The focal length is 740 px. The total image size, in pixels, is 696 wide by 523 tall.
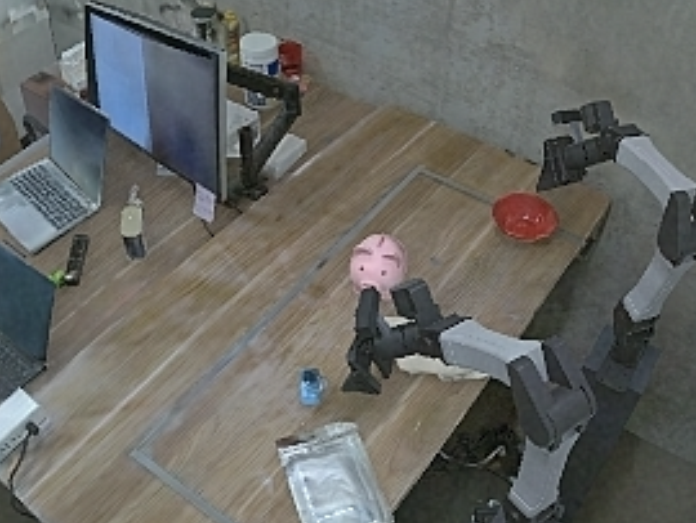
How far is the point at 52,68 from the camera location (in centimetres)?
254.8

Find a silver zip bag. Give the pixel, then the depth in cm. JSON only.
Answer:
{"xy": [351, 493], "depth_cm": 125.9}

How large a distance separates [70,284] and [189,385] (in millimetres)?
451

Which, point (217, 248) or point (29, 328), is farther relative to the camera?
point (217, 248)

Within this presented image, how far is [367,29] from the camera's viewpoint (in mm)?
2066

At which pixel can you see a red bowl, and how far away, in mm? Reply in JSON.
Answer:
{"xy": [529, 225], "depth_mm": 1779}

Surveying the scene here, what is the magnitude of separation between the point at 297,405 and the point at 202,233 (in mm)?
588

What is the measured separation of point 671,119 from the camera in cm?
164.0

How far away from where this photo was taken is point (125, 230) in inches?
66.72

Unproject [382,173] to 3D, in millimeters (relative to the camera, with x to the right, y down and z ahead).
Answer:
(90, -228, 1918)

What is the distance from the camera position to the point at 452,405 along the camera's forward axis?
141.2cm

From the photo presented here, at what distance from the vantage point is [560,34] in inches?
66.93

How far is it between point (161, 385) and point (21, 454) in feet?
1.04

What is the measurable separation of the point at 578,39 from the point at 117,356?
128.6 cm

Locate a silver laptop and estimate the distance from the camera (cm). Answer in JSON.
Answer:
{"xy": [39, 197], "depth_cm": 188.2}

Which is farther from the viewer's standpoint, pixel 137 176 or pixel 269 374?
pixel 137 176

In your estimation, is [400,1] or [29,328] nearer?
[29,328]

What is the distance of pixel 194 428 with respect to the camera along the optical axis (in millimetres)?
1371

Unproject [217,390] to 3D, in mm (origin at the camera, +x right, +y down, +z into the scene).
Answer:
(-260, 253, 1435)

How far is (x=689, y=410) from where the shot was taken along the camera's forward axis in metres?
2.13
